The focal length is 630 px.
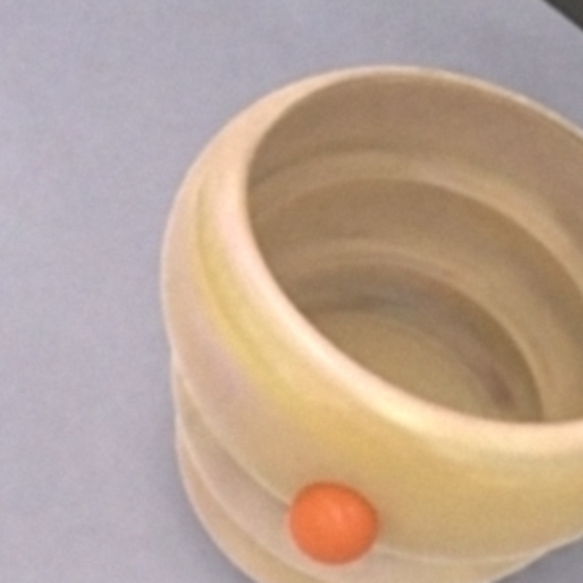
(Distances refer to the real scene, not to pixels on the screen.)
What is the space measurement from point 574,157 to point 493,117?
0.021 metres

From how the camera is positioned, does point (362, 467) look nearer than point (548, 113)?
Yes

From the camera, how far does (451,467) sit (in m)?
0.075

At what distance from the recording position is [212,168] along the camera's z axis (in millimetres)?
101

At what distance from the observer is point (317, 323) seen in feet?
0.657

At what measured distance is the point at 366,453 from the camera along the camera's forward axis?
3.00 inches

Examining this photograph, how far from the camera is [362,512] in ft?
0.247

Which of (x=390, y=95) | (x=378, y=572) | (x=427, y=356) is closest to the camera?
(x=378, y=572)

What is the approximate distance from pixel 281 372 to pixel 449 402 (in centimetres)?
12.2

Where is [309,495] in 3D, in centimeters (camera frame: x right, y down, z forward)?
(0.2, 2.6, 7.8)

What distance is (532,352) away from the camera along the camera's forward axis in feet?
0.535

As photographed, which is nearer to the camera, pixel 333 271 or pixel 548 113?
pixel 548 113

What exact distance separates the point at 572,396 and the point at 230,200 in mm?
106

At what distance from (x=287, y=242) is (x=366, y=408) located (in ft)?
0.315

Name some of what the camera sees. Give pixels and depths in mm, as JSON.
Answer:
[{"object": "cream ribbed cup", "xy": [406, 358], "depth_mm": 196}]

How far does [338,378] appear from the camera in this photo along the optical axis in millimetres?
78

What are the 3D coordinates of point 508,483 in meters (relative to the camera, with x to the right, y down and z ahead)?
(0.028, 0.024, 0.075)

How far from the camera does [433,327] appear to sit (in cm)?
20.0
